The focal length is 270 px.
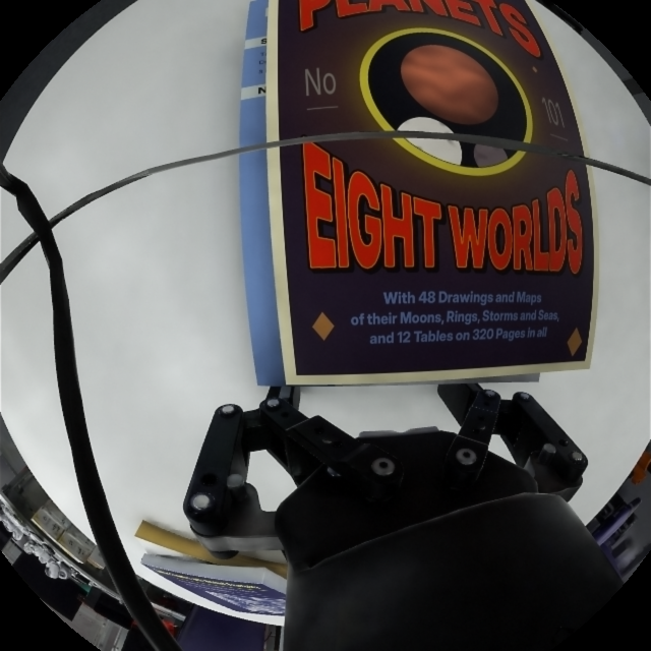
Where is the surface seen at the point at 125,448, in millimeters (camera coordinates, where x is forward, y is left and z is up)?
(180, 179, -110)

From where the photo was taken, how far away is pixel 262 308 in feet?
0.375

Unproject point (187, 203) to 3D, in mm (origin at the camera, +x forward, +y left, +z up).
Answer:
(125, 75, 66)

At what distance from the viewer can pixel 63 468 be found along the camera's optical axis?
20.5 centimetres

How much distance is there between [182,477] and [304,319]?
0.204m

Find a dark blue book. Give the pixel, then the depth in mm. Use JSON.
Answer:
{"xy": [194, 578], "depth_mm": 190}

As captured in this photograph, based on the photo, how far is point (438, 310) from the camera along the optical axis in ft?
0.269

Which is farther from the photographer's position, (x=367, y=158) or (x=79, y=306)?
(x=79, y=306)

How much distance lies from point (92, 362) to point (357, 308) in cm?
20.6

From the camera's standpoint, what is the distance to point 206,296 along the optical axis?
141 mm

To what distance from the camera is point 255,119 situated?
3.52 inches

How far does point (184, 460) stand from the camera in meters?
0.180

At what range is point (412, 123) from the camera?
0.066m

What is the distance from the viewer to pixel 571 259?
7.0 centimetres

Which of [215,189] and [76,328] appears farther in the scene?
[76,328]

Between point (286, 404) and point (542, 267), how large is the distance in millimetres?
113

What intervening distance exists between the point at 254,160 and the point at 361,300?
0.241 feet

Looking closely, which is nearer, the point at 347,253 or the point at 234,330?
the point at 347,253
